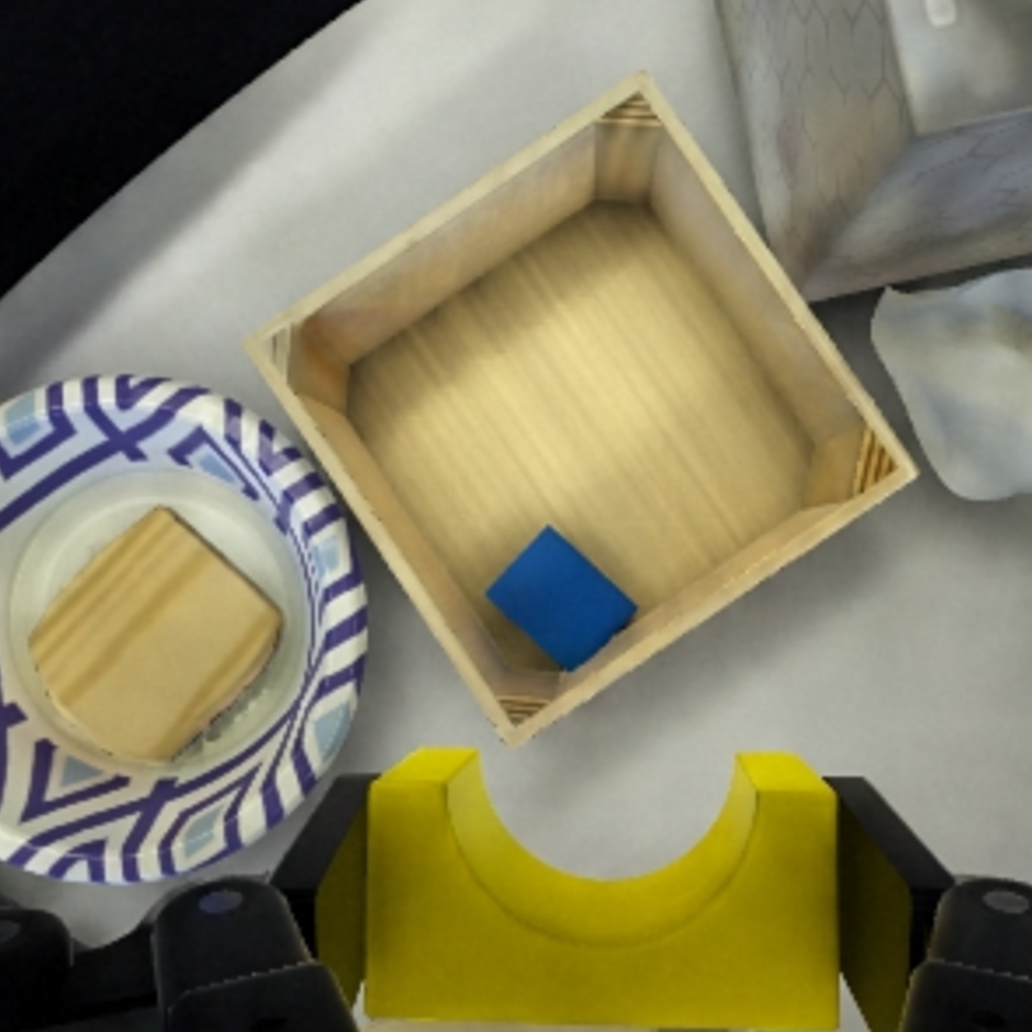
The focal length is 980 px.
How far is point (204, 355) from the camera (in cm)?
32.8
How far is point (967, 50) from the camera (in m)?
0.191
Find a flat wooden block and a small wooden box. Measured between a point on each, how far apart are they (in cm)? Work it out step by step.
Flat wooden block: pixel (201, 641), depth ≈ 31.5 cm
Small wooden box: pixel (505, 348), depth ≈ 32.2 cm
Gap in the image plane ≈ 13.7 cm
Depth gap = 32.2 - 31.5 = 0.7 cm
Distance = sqrt(gap in the image plane^2 + depth gap^2) = sqrt(13.7^2 + 0.7^2) = 13.7 cm
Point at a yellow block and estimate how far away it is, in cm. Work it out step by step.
Position in the image: (442, 942)
Edge pixels: (368, 887), (839, 892)
Size in the image = sqrt((839 - 368)^2 + (892 - 887)^2) = 471 px
Real size ≈ 5.9 cm
Depth = focal length * real size / size in the image = 980 * 5.9 / 471 = 12.3 cm
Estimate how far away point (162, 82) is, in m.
1.099
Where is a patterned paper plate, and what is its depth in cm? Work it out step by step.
Position in the image: (103, 460)
Edge pixels: (115, 374), (115, 884)
Size in the image = 884 - 374 = 510 px
Real size ≈ 14.9 cm
Depth = focal length * real size / size in the image = 980 * 14.9 / 510 = 28.6 cm
